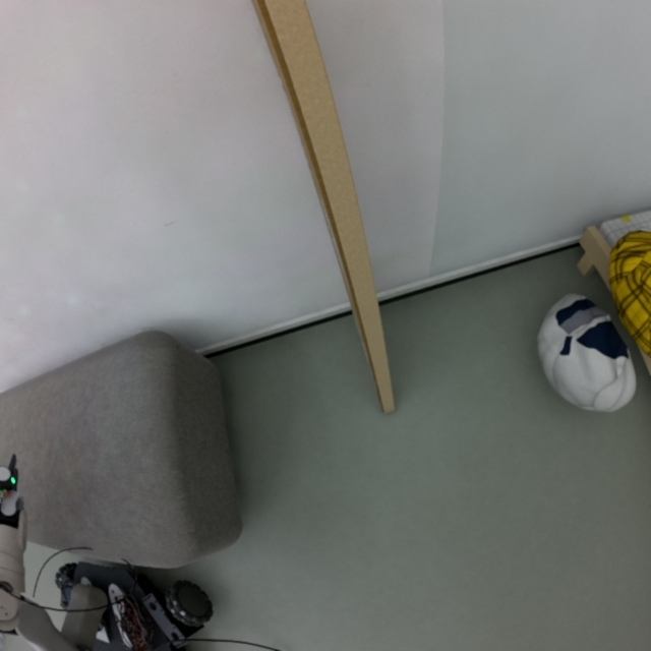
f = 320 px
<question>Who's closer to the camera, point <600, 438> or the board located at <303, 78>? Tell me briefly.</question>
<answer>The board located at <303, 78>, it seems.</answer>
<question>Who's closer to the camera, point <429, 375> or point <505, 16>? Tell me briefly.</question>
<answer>Point <505, 16>, it seems.</answer>
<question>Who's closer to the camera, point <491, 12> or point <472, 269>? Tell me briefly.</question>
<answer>Point <491, 12>, it seems.</answer>
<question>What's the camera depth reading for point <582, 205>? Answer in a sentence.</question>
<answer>The camera is 698 millimetres from point <582, 205>.</answer>
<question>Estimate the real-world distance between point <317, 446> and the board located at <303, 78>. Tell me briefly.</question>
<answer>Somewhere around 815 millimetres.</answer>
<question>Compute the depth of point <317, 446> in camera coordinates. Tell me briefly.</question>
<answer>823 millimetres or so.</answer>
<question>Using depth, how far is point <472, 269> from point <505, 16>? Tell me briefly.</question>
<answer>Around 702 millimetres, point to point.</answer>
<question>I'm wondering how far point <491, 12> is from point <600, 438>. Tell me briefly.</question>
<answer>Best guess: 1038 millimetres.</answer>
